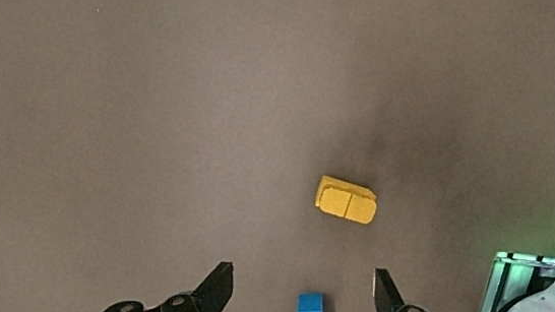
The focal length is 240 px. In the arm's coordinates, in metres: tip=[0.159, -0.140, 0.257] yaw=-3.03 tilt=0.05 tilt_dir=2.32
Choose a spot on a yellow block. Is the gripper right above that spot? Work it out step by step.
Yellow block: at (328, 189)
Spot straight below the gripper: (310, 205)
Offset right in the image ≈ 0.020 m
Offset up in the image ≈ 0.034 m
Image right, in the arm's axes = (cos(yaw), sin(yaw)) = (cos(-3.03), sin(-3.03)) = (-0.994, -0.111)
Image up, in the arm's axes = (-sin(yaw), cos(yaw)) = (0.111, -0.994)
Move = offset right × image right + offset up × image up = 0.020 × (-0.994, -0.111) + 0.034 × (0.111, -0.994) = (-0.016, -0.036) m
New position = tip + move = (0.159, -0.140) + (-0.016, -0.036) = (0.143, -0.176) m
Distance to move = √((-0.016)² + (-0.036)²) = 0.039 m
Lined up (within 0.02 m)? 0.039 ≥ 0.02, so no
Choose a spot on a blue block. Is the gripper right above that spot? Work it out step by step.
Blue block: at (311, 307)
Spot straight below the gripper: (310, 205)
Offset right in the image ≈ 0.003 m
Offset up in the image ≈ -0.126 m
Image right, in the arm's axes = (cos(yaw), sin(yaw)) = (cos(-3.03), sin(-3.03)) = (-0.994, -0.111)
Image up, in the arm's axes = (-sin(yaw), cos(yaw)) = (0.111, -0.994)
Move = offset right × image right + offset up × image up = 0.003 × (-0.994, -0.111) + (-0.126) × (0.111, -0.994) = (-0.017, 0.125) m
New position = tip + move = (0.159, -0.140) + (-0.017, 0.125) = (0.142, -0.015) m
Distance to move = √((-0.017)² + 0.125²) = 0.126 m
Lined up (within 0.02 m)? 0.126 ≥ 0.02, so no
